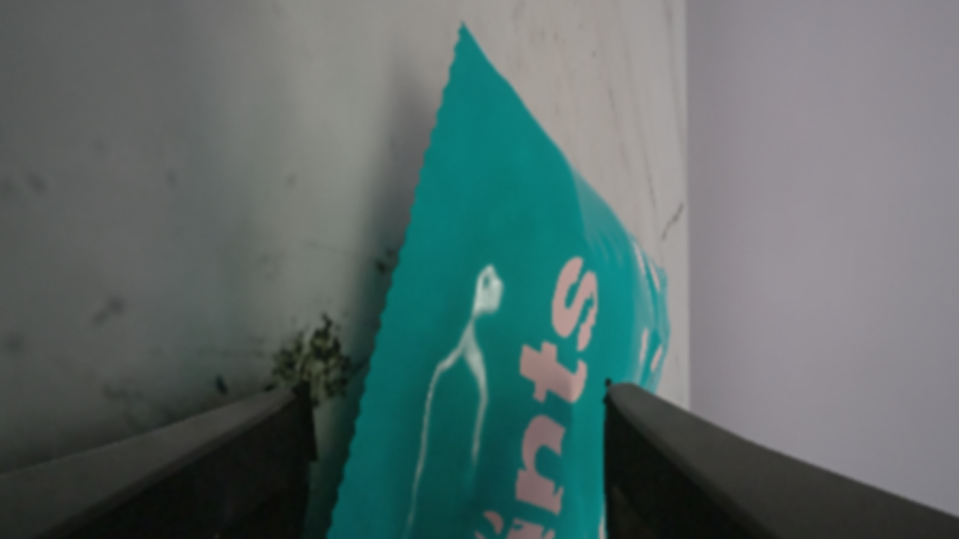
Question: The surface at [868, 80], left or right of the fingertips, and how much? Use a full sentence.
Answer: With respect to the gripper tips, the lateral displacement of the surface at [868, 80] is 232mm to the right.

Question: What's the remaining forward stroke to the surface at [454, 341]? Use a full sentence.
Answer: Along the tool axis, the surface at [454, 341] sits beyond the tool tip by 8mm.

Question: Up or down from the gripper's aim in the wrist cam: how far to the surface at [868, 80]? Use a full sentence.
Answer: On the wrist cam picture, the surface at [868, 80] is away from where the fingers aim, vertically, by 20mm up.

